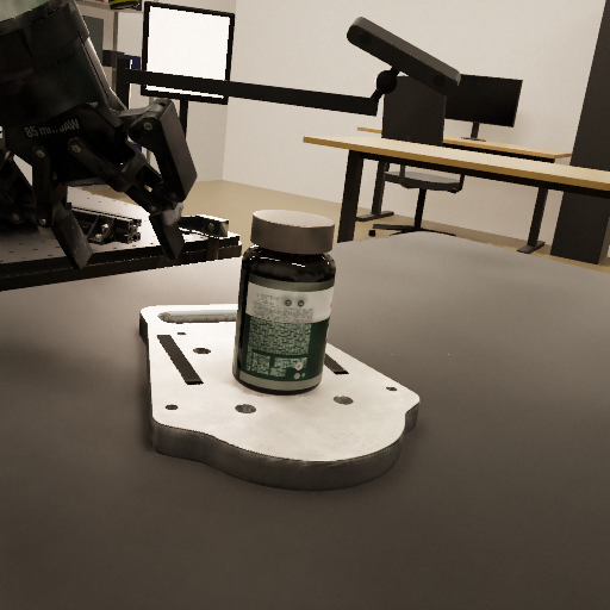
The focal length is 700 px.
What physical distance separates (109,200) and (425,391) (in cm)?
79.0

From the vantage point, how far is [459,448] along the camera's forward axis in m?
0.473

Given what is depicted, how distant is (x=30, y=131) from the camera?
16.97 inches

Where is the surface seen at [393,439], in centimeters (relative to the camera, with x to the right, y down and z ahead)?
(5.4, 8.2, 43.1)

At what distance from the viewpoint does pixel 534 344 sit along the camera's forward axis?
707mm

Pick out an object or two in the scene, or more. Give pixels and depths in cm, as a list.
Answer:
- black stand (143,49): 171.2 cm
- dark pill bottle (265,318): 45.4 cm
- metal plate (358,402): 47.7 cm

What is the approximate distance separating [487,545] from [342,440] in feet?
0.330

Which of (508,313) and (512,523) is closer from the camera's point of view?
(512,523)

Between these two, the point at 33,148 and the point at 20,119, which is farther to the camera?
the point at 33,148

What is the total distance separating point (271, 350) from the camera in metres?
0.458

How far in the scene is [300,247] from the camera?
1.453 ft

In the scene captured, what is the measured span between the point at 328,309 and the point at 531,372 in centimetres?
25.3

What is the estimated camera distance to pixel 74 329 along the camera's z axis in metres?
0.603

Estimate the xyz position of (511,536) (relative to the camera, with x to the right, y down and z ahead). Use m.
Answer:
(0.112, 0.125, 0.381)

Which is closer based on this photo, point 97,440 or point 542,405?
point 97,440

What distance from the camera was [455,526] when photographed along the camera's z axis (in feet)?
1.262

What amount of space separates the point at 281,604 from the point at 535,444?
25.1cm

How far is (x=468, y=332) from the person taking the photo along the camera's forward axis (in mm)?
720
